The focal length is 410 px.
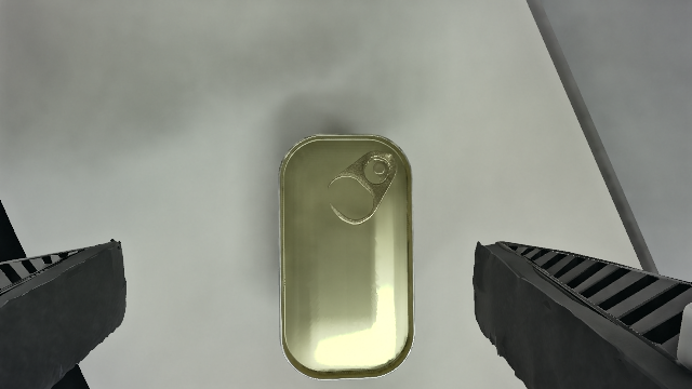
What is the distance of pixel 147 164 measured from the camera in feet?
0.69

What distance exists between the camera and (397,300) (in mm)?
171

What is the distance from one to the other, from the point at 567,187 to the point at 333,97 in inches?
5.46

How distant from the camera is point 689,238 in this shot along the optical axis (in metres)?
0.20

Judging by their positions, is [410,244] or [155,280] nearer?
[410,244]

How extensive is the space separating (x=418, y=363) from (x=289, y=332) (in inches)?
3.45

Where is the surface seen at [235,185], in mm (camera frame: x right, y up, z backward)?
(-58, 5, -213)

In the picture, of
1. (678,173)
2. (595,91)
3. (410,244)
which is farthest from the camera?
(595,91)

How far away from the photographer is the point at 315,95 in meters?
0.22

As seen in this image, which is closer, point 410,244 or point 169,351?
point 410,244

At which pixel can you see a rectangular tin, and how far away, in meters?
[319, 259], 0.168 meters

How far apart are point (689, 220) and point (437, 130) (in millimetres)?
128

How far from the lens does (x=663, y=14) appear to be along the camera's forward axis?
0.544ft

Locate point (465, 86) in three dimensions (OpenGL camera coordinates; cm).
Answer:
(6.6, 5.9, -22.3)

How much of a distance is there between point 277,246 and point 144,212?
0.07 metres

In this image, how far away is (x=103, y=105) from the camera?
210 millimetres

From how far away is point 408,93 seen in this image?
0.724 ft

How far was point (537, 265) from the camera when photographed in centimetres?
8.9
